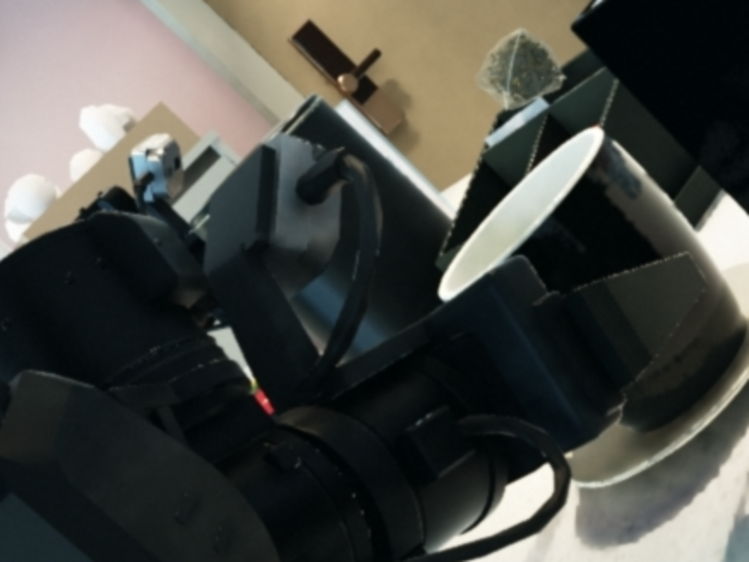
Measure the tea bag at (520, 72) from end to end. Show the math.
Actual size ≈ 4.3 cm
Opposite edges: (494, 99), (548, 45)
Size in pixels = √((548 − 494)² + (99 − 45)²) = 76 px
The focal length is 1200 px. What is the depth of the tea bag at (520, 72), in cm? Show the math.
Distance = focal length × actual size / size in pixels = 1200 × 4.3 / 76 = 67.9 cm
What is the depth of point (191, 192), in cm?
229.5
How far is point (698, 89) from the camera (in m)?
0.290
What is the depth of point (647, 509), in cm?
42.9
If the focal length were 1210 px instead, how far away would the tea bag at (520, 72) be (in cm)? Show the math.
Distance = focal length × actual size / size in pixels = 1210 × 4.3 / 76 = 68.5 cm
